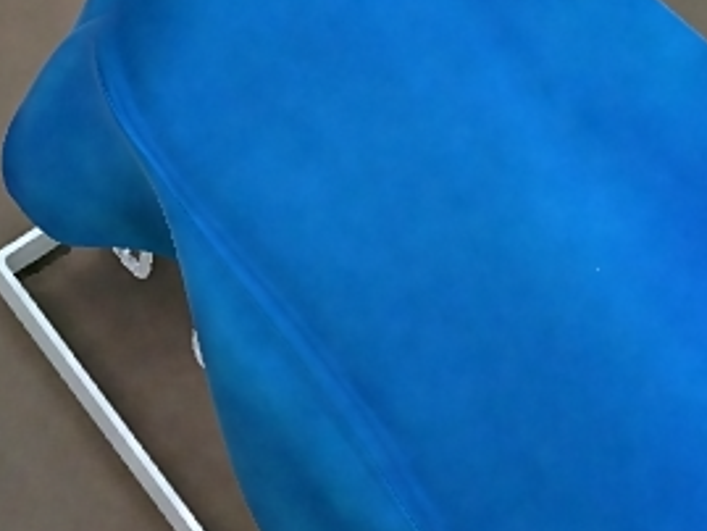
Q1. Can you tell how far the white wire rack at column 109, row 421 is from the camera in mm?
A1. 828

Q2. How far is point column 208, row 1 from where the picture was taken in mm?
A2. 701

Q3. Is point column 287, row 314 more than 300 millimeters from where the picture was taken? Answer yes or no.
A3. Yes

